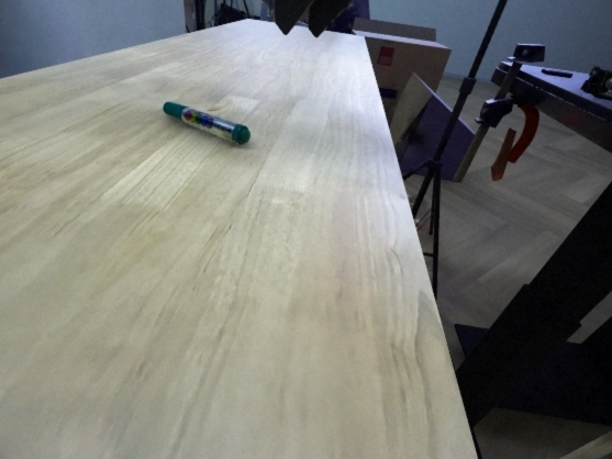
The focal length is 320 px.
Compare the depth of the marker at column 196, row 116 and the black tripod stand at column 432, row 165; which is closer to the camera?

the marker

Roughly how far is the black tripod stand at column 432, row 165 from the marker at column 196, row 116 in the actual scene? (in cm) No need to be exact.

around 88cm

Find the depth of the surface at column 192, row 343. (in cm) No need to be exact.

around 15cm

